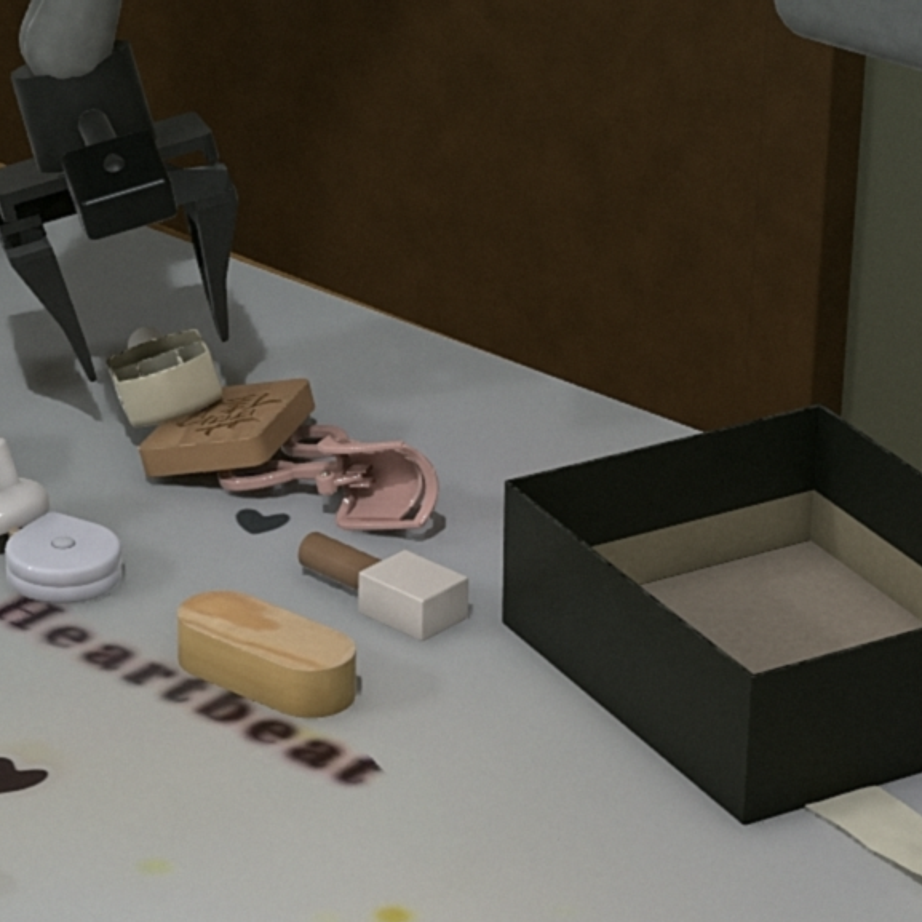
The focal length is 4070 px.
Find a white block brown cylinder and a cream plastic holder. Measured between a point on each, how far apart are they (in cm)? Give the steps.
White block brown cylinder: pixel (398, 579), depth ≈ 175.4 cm
Cream plastic holder: pixel (178, 390), depth ≈ 188.2 cm
Gap in the image plane ≈ 13.8 cm
Depth gap = 188.2 − 175.4 = 12.8 cm
Straight-line distance = √(gap in the image plane² + depth gap²) = √(13.8² + 12.8²) = 18.8 cm
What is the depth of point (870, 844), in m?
1.608
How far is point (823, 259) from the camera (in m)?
2.912
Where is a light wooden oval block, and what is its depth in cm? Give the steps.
Position in the image: (210, 639)
Edge pixels: (177, 618), (356, 690)
Apparent size = √((356 − 177)² + (690 − 618)²) = 193 px
True size ≈ 8.3 cm
Distance = focal length × true size / apparent size = 4070 × 8.3 / 193 = 175.0 cm
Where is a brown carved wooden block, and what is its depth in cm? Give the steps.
Position in the image: (227, 433)
Edge pixels: (145, 438), (306, 418)
Apparent size = √((306 − 145)² + (438 − 418)²) = 162 px
True size ≈ 7.5 cm
Distance = focal length × true size / apparent size = 4070 × 7.5 / 162 = 188.4 cm
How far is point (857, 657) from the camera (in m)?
1.614
